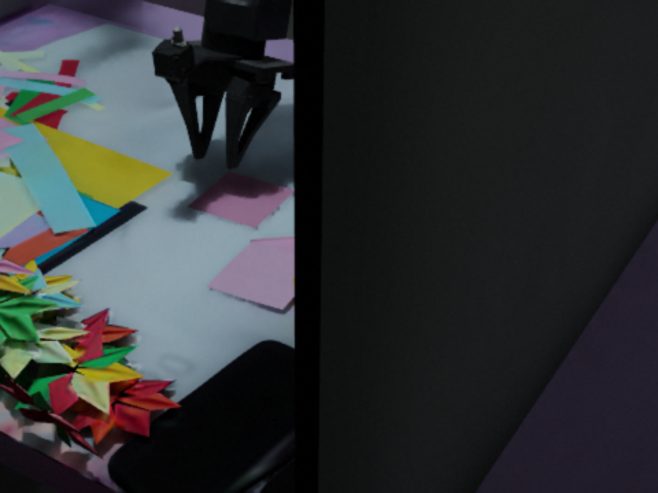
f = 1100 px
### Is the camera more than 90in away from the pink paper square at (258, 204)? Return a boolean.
false

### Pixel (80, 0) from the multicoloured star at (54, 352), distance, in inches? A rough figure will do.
Straight line: 29in.

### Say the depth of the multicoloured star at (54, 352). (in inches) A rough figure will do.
30in, roughly.

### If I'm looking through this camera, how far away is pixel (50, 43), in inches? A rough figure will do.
About 51in from the camera.

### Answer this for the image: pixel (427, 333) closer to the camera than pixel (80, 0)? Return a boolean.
true

